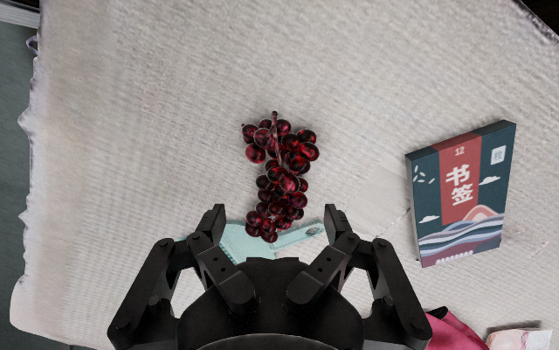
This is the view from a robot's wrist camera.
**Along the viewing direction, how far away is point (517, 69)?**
About 19.5 cm from the camera.

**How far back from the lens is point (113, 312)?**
35.6 cm from the camera.

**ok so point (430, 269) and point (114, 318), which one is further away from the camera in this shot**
Point (430, 269), I'd say.

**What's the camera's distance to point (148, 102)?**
20.9 cm.

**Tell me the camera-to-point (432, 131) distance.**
Looks like 22.0 cm.

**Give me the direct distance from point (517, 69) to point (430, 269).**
Just about 25.8 cm.

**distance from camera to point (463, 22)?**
That's 18.0 cm.

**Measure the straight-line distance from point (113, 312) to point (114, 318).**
It's about 37.0 cm.

